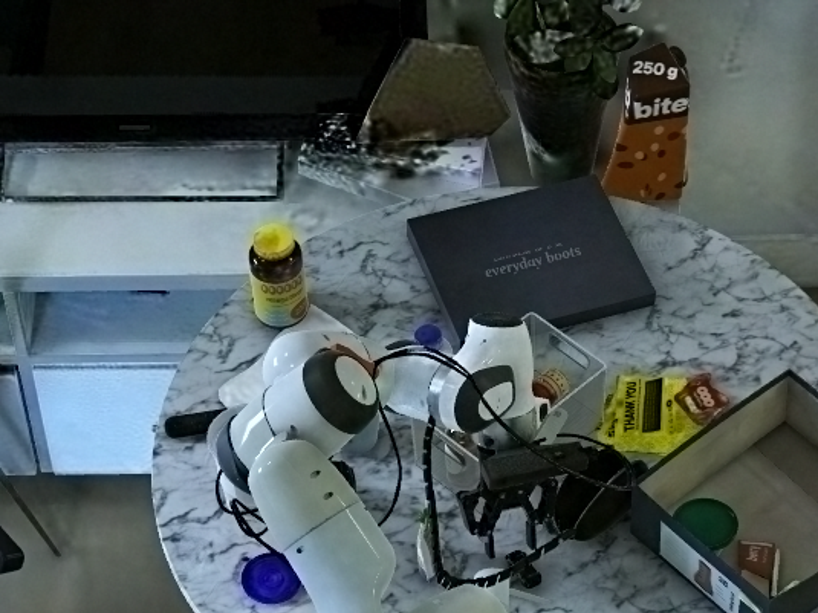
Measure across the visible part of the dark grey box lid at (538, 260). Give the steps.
Actual size ≈ 31.4 cm
Edge pixels: (429, 286), (628, 239)
Size in pixels = √((628 - 429)² + (286 - 239)²) = 204 px
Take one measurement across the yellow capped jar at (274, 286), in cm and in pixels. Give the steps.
Actual size ≈ 7.9 cm
Edge pixels: (252, 289), (305, 282)
Size in pixels = √((305 - 252)² + (289 - 282)²) = 53 px
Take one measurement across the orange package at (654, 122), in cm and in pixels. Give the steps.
Actual size ≈ 11.2 cm
Edge pixels: (620, 115), (687, 130)
Size in pixels = √((687 - 620)² + (130 - 115)²) = 69 px
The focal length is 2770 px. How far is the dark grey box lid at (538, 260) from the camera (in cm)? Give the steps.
Distance = focal length · actual size / size in pixels = 2770 · 31.4 / 204 = 426.4 cm
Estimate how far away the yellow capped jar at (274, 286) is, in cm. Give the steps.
Distance = focal length · actual size / size in pixels = 2770 · 7.9 / 53 = 412.9 cm
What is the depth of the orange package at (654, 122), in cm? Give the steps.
Distance = focal length · actual size / size in pixels = 2770 · 11.2 / 69 = 449.6 cm
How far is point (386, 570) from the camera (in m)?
3.189
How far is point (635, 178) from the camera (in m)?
4.432
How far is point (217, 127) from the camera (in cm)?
451.8
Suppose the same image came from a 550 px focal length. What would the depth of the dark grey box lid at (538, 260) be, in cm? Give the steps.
Distance = focal length · actual size / size in pixels = 550 · 31.4 / 204 = 84.7 cm
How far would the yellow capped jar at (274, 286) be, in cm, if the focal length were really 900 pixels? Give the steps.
Distance = focal length · actual size / size in pixels = 900 · 7.9 / 53 = 134.2 cm
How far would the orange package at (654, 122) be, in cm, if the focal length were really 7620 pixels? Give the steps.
Distance = focal length · actual size / size in pixels = 7620 · 11.2 / 69 = 1236.9 cm
